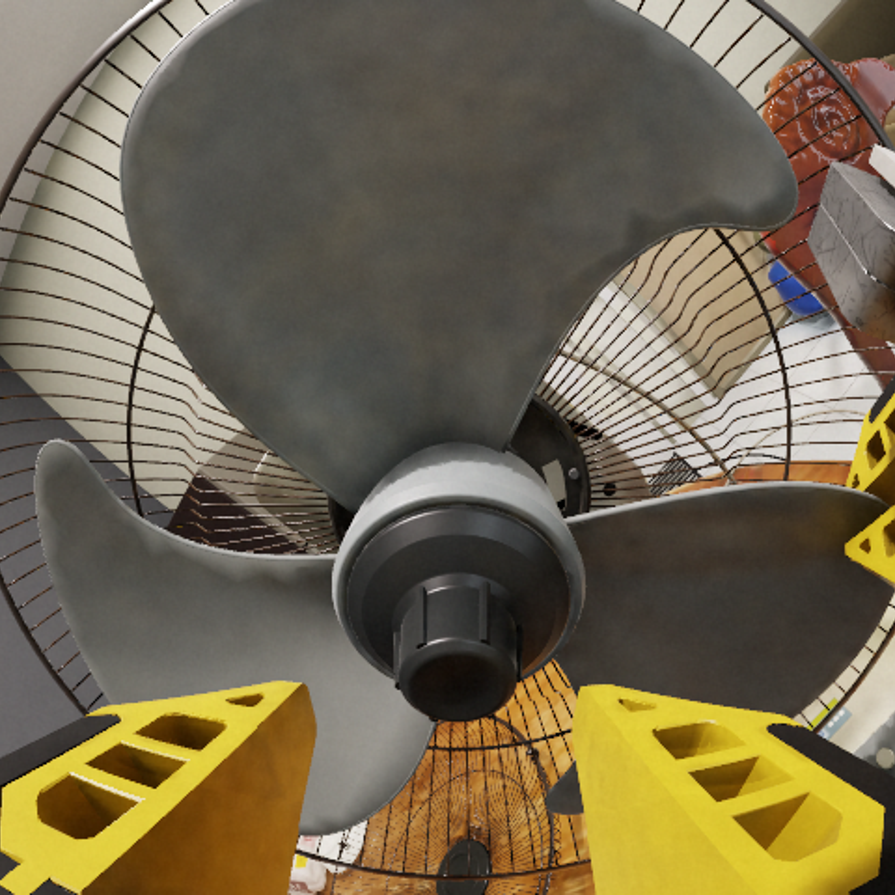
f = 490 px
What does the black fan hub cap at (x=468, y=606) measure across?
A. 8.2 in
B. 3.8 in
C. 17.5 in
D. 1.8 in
D

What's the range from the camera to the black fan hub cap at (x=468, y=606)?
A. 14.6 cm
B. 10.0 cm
B

